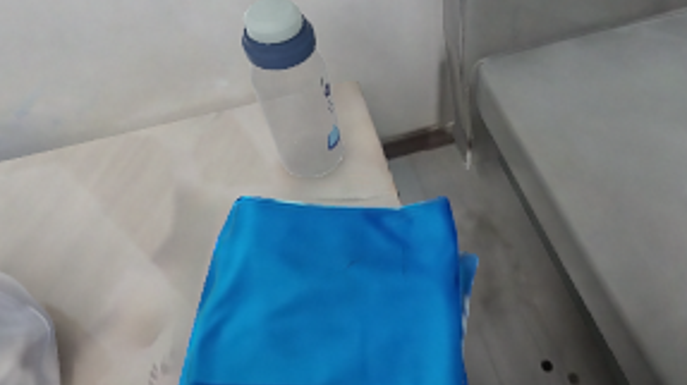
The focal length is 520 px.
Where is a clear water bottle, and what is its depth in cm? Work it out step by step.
Location: (309, 135)
Endpoints: (268, 124), (334, 108)
Apparent size = √((334 - 268)² + (124 - 108)²) = 68 px
Physical size ≈ 7.7 cm
Depth = focal length × physical size / apparent size = 520 × 7.7 / 68 = 58.9 cm
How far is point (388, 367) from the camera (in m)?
0.434
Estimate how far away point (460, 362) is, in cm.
43.9
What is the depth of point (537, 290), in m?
1.022
